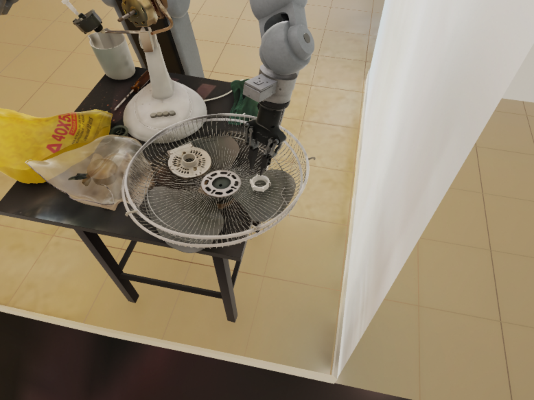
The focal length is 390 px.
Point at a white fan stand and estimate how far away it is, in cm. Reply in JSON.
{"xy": [178, 102], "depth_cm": 109.6}
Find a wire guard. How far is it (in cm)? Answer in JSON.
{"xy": [175, 242], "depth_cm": 75.2}
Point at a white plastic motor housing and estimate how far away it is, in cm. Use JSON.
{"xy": [122, 62], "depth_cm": 116.1}
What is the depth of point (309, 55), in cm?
70.5
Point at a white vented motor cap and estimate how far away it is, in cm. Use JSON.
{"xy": [186, 150], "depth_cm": 97.9}
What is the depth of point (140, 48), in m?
1.423
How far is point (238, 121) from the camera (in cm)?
103.9
